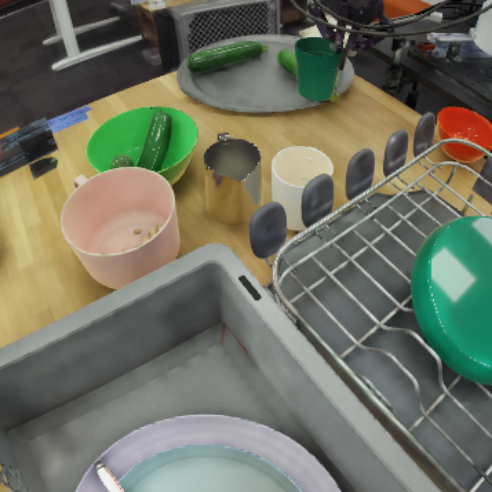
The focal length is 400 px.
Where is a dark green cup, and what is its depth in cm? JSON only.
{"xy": [323, 70], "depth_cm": 55.5}
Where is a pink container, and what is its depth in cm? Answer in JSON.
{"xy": [94, 225], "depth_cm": 46.8}
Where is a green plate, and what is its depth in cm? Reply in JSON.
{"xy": [477, 290], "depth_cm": 31.8}
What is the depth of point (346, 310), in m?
0.388
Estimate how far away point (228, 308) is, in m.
0.352
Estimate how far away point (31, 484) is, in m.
0.266
